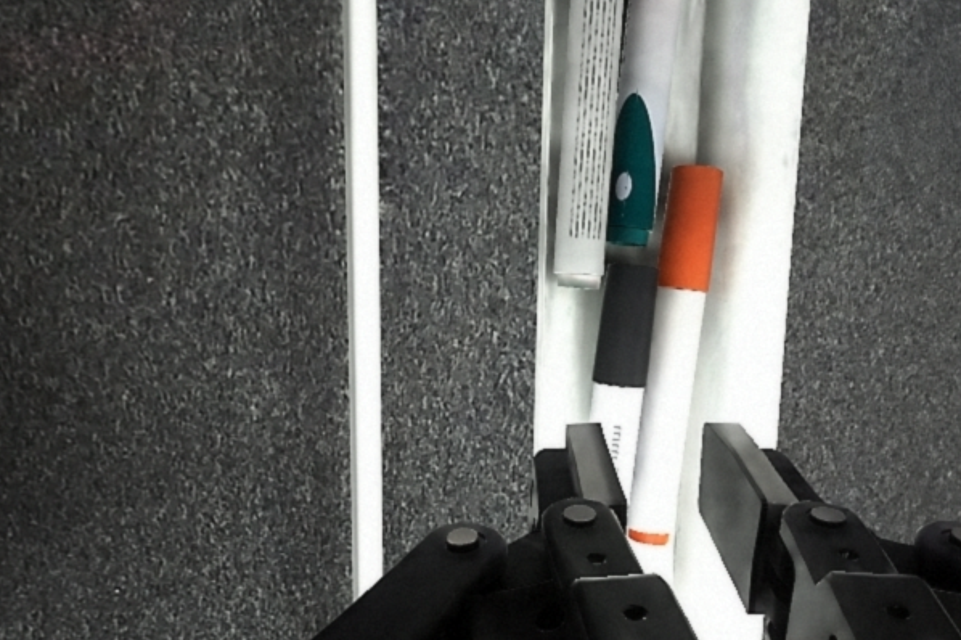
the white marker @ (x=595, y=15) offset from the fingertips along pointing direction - 12 centimeters
